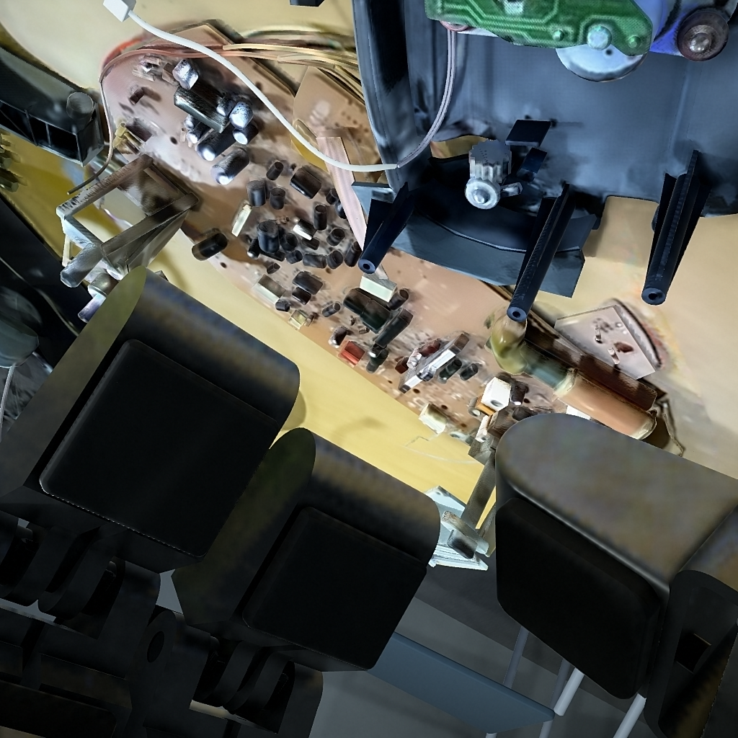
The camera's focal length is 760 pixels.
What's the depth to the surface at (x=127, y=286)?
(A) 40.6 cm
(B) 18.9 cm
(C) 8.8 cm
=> C
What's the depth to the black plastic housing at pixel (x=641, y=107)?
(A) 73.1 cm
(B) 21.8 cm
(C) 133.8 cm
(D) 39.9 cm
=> B
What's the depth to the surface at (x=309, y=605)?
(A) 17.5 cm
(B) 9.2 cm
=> B
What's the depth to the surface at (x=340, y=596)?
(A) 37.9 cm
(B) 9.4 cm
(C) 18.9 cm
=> B
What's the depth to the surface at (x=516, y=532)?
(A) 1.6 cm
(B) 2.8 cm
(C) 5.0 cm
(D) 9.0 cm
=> D
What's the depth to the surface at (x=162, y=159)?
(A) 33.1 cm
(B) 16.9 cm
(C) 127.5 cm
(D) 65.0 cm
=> A
